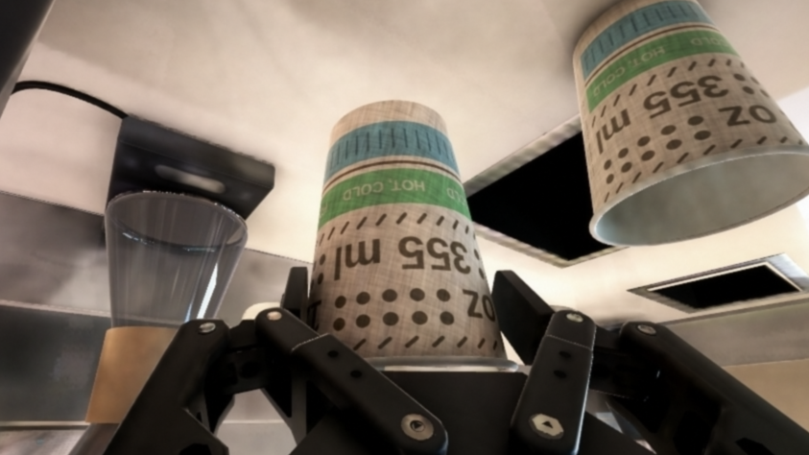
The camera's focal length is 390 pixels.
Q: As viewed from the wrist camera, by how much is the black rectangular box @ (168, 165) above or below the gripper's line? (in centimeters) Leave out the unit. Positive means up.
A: 2.5
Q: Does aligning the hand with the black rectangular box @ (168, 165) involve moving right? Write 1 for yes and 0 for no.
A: 0
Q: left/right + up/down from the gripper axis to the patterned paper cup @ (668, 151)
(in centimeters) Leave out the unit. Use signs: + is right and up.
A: (11.5, 5.3)
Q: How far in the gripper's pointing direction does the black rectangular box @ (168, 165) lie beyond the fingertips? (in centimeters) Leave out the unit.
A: 15.4
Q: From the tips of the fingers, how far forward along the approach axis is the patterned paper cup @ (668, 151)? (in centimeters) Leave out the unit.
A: 1.0
